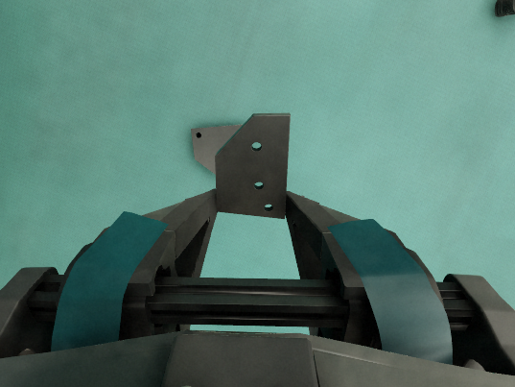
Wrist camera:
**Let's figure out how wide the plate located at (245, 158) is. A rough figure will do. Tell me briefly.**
It measures about 4 centimetres.

